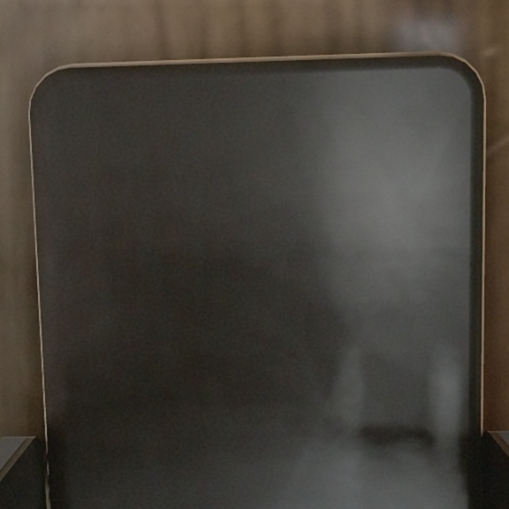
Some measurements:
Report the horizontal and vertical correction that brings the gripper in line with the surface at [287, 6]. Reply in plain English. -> Shift 0.005 m to the right and 0.092 m up.
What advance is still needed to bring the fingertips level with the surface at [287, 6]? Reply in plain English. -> 0.009 m forward.
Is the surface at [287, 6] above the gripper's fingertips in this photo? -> Yes.
